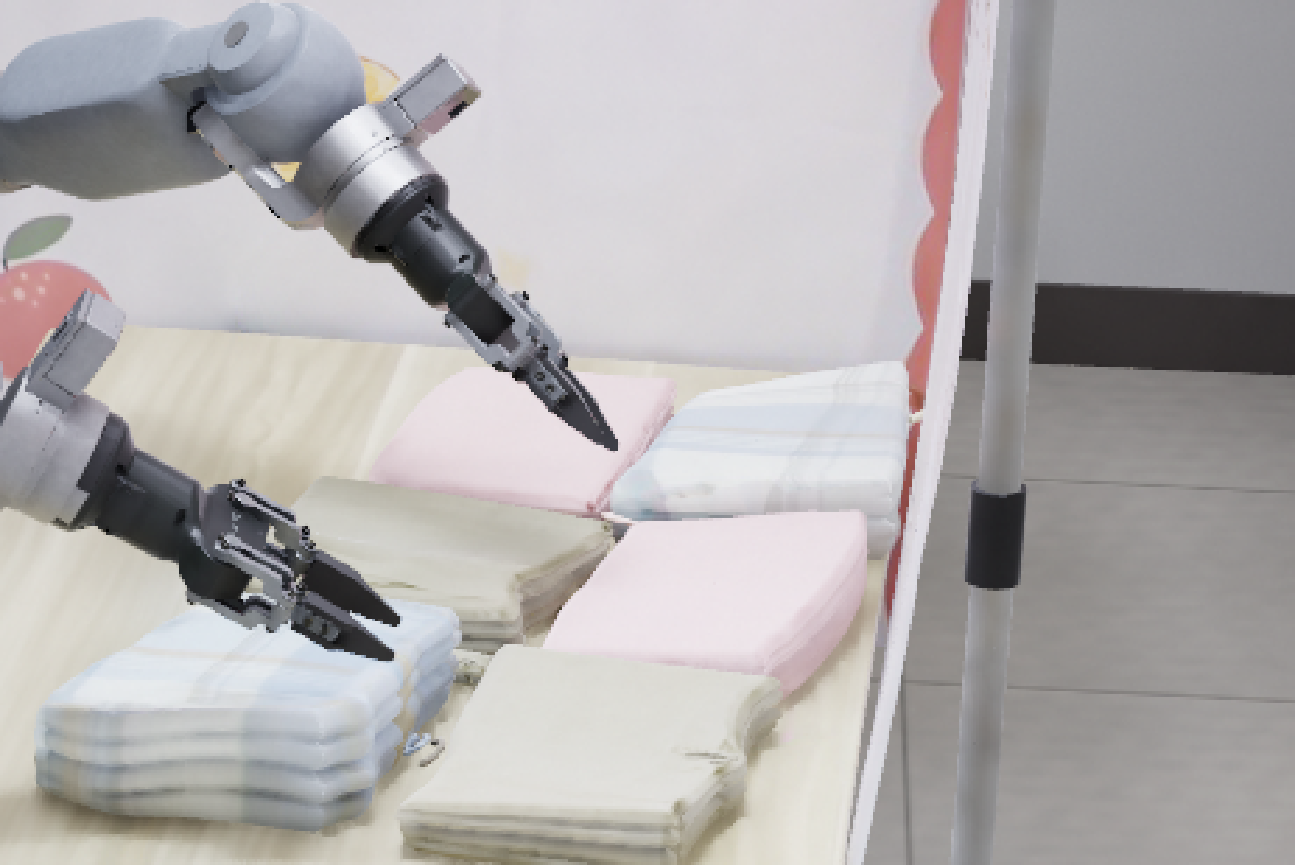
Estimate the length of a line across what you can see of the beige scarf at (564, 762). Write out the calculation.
Actual size ≈ 17.2 cm
Edge pixels: (447, 747), (746, 786)
Apparent size = sqrt((746 - 447)^2 + (786 - 747)^2) = 302 px
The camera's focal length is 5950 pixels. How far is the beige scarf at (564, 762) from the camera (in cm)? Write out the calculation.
Distance = focal length * actual size / apparent size = 5950 * 17.2 / 302 = 338.9 cm
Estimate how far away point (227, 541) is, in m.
3.239
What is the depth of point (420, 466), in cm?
383.8
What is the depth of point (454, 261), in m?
3.607
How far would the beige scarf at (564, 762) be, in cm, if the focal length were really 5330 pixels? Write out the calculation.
Distance = focal length * actual size / apparent size = 5330 * 17.2 / 302 = 303.6 cm
